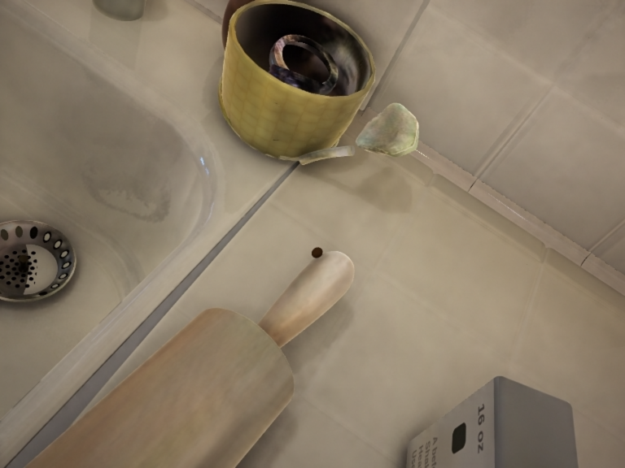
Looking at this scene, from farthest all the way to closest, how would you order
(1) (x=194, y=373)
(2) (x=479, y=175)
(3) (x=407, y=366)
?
(2) (x=479, y=175)
(3) (x=407, y=366)
(1) (x=194, y=373)

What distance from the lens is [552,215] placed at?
0.50 metres

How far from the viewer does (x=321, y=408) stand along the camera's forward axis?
1.128ft

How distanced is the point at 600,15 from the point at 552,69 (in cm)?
4.6

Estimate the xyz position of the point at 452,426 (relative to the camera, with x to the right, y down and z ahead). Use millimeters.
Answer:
(70, 96, 302)

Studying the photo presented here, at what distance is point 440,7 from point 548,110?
109mm

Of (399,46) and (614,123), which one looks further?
(399,46)

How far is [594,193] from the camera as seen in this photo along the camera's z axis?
47.1 centimetres

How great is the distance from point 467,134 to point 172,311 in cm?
27.9

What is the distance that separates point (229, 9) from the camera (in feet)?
1.54

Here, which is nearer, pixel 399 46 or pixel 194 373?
pixel 194 373

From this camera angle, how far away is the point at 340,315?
388 mm

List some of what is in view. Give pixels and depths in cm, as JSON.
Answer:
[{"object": "wooden rolling pin", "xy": [210, 358], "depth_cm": 26.8}, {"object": "sink strainer", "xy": [10, 274], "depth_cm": 54.3}, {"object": "yellow round container", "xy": [299, 92], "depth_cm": 39.6}]

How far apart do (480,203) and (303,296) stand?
242 millimetres

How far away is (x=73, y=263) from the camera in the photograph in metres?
0.56

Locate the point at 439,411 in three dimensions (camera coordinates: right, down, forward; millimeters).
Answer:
(77, 108, 370)

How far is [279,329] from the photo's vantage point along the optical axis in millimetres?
313

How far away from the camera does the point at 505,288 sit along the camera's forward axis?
0.46 m
